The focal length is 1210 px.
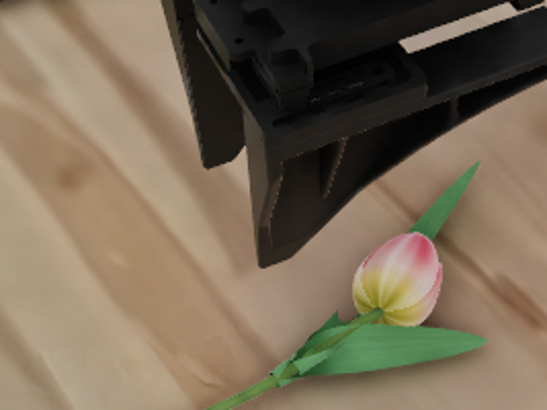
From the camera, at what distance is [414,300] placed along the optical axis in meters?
0.51

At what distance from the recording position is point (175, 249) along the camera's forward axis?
566 mm

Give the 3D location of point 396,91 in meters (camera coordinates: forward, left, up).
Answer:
(0.344, -0.035, 0.032)

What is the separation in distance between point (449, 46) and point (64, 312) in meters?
0.25

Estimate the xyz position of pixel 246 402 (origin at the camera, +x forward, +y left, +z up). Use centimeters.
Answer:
(51.0, 1.1, -8.3)

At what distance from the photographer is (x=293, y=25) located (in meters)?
0.34

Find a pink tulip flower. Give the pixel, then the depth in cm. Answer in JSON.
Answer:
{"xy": [414, 271], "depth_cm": 51.5}

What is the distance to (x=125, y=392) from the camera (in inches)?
20.21

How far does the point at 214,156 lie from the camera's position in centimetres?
44.1

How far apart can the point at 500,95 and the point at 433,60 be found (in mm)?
24

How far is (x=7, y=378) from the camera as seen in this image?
1.699 feet

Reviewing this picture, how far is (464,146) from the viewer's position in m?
0.61

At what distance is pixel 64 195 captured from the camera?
0.59m
